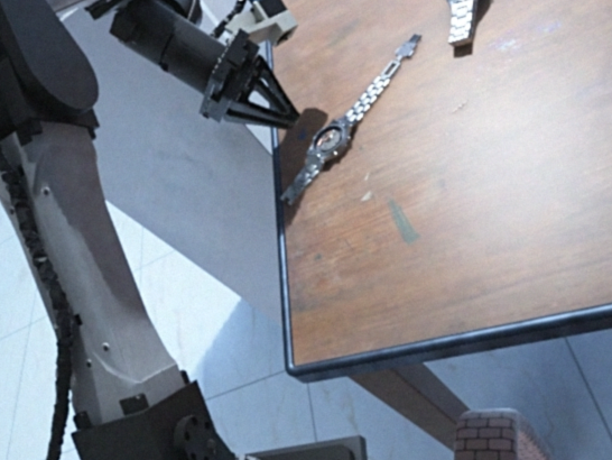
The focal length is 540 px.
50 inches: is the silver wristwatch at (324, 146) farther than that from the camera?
no
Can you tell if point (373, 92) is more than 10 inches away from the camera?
yes
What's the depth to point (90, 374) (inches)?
about 13.3 inches
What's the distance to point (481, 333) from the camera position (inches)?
about 16.7 inches
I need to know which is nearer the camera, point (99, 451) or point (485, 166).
point (99, 451)
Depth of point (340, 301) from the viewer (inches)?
about 20.1 inches
